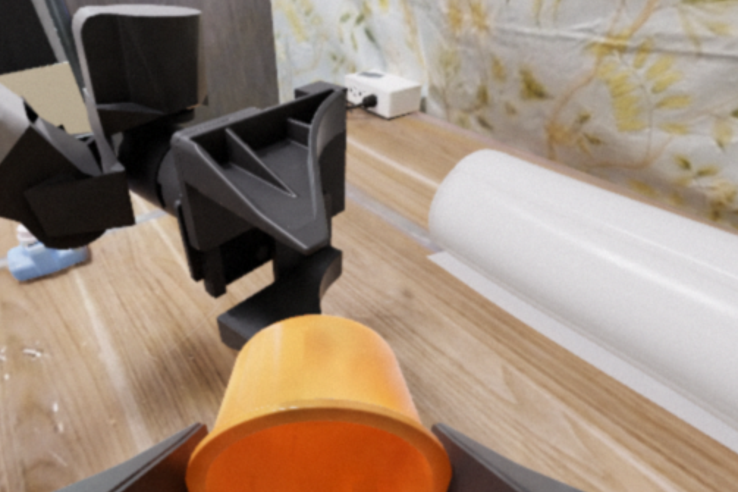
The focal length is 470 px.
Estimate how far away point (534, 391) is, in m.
0.362
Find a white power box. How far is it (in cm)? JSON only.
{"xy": [393, 102], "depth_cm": 79.8}
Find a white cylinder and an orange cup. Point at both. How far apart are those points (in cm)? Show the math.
White cylinder: at (589, 285), depth: about 34.3 cm
Orange cup: at (330, 406), depth: about 9.1 cm
Gap in the image plane: about 20.0 cm
Depth gap = 34.3 - 9.1 = 25.2 cm
Distance = sqrt(gap in the image plane^2 + depth gap^2) = sqrt(20.0^2 + 25.2^2) = 32.2 cm
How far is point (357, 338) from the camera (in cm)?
11.9
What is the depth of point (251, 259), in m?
0.303
